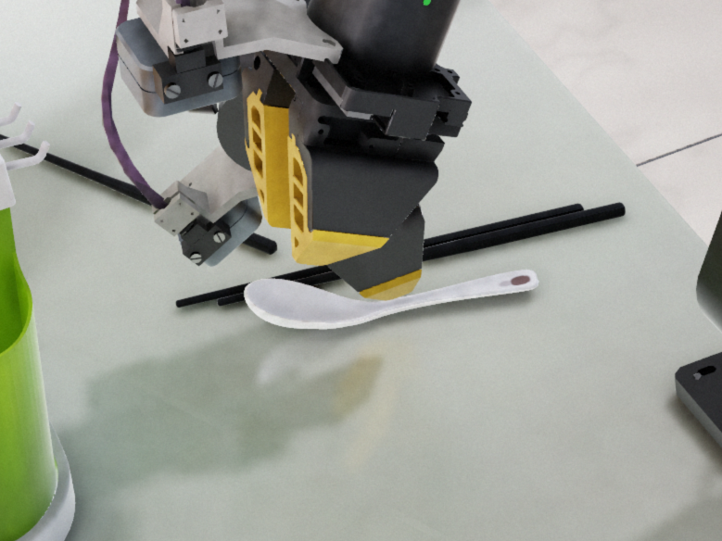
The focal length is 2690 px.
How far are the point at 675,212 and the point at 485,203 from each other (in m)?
0.111

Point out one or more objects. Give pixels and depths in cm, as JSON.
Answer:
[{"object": "black chopstick", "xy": [85, 172], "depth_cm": 163.3}, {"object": "white spoon", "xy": [293, 303], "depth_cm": 149.4}]

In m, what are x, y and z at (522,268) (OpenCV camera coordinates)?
(0.091, -0.001, 1.519)

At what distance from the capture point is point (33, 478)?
4.393ft

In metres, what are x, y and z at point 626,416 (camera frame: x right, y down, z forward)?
(0.138, 0.076, 1.407)

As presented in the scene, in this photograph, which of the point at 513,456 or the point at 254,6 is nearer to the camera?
the point at 254,6

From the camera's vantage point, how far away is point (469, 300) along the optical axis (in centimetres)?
150.0

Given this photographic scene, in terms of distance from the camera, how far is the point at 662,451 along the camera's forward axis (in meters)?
1.381

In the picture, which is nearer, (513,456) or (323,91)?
(323,91)

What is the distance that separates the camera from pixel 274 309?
58.56 inches

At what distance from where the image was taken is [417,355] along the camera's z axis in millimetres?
1466

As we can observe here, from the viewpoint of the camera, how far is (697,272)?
4.918ft

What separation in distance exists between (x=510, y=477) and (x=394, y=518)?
64 millimetres

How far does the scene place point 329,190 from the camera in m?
1.080

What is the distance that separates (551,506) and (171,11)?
1.405 feet

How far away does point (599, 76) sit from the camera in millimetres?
2966

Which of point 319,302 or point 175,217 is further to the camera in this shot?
point 319,302

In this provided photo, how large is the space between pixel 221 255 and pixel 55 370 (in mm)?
125
